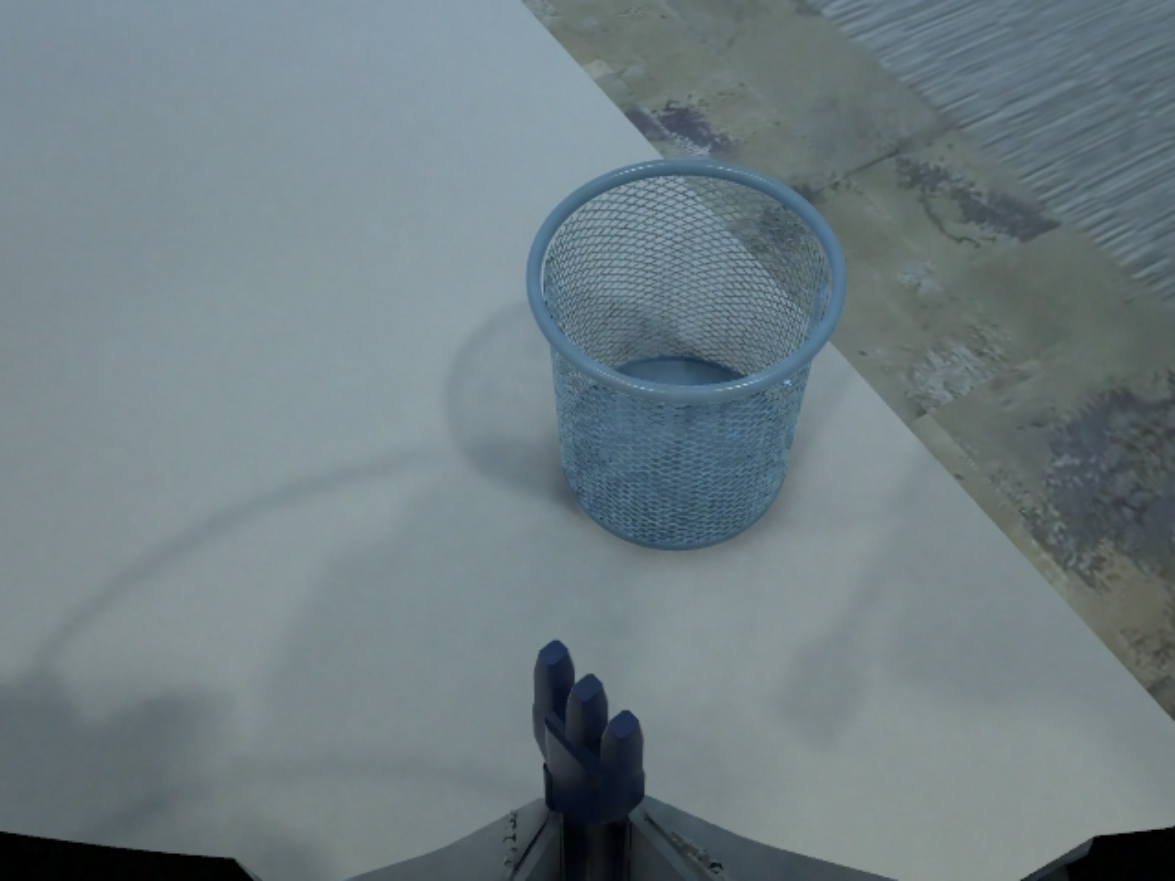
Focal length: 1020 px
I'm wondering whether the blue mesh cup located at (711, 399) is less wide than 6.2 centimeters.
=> No.
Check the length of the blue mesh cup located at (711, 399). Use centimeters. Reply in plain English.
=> Somewhere around 12.2 centimeters.
